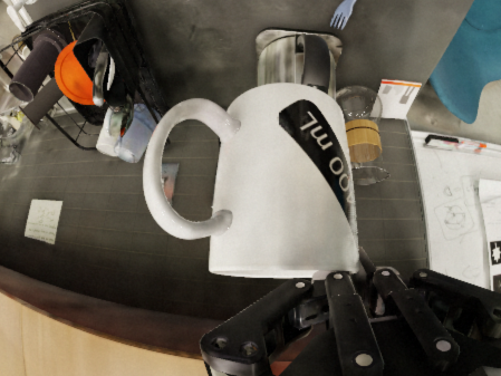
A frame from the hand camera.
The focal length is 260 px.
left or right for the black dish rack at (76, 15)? left
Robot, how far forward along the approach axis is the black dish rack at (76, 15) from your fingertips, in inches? about 3.9 in
